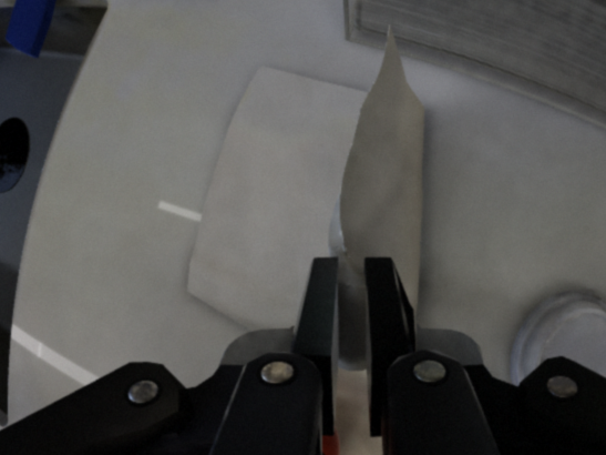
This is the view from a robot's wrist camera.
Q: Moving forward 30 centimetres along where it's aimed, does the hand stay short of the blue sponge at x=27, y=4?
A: no
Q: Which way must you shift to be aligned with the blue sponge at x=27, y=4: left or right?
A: left
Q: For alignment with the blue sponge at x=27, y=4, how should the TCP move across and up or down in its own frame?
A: left: 31.6 centimetres, up: 15.6 centimetres
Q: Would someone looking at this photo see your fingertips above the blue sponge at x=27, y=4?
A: no
